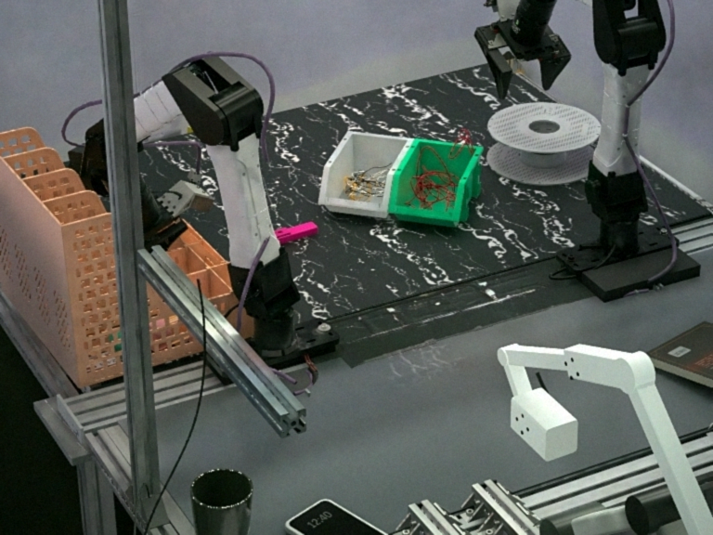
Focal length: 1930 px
Query: Camera distance of the white round plastic spool near (563, 139) in feet?
Result: around 11.0 feet
Query: Can you tell if the tumbler near (228, 489) is more than 3.7 feet away from the camera? (yes/no)
Result: yes
Query: What's the 3D distance the white round plastic spool near (563, 139) to the pink cutter near (311, 228) in feet?
Result: around 1.6 feet
